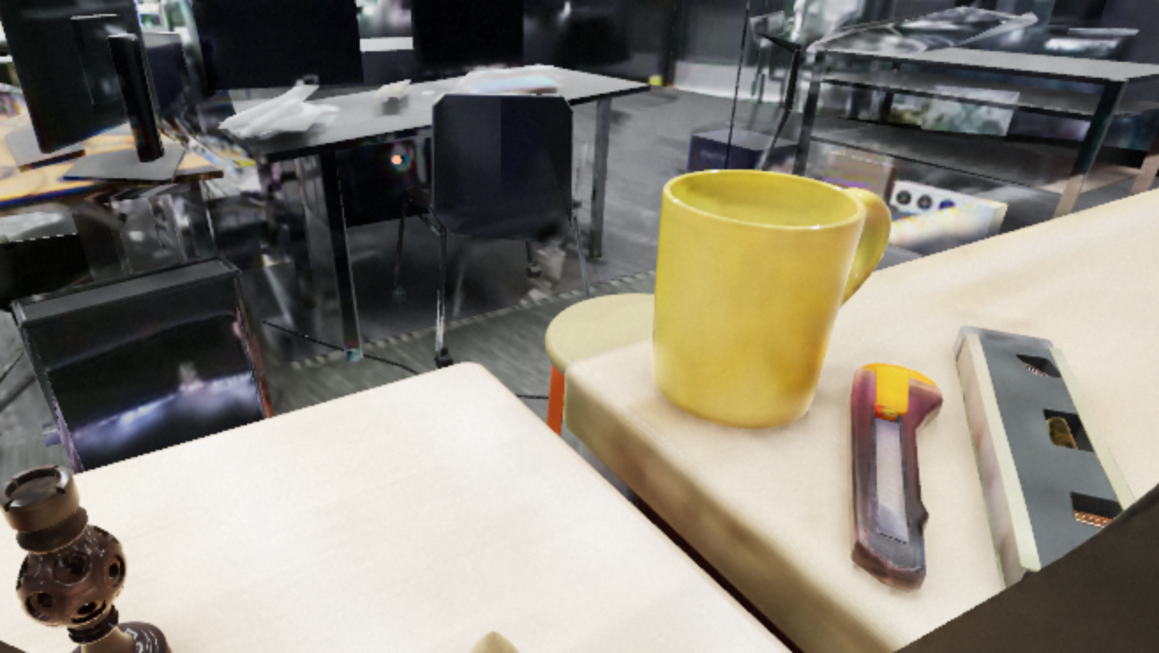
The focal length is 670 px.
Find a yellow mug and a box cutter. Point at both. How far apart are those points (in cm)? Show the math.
Yellow mug: at (778, 285), depth ≈ 27.6 cm
Box cutter: at (884, 422), depth ≈ 29.9 cm
Offset across the image ≈ 8.1 cm
Depth offset = 29.9 - 27.6 = 2.3 cm
Total distance = √(offset across the image² + depth offset²) = √(8.1² + 2.3²) = 8.4 cm
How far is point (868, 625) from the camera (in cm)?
22.5
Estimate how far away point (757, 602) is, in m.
0.271
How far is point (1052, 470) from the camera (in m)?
0.263
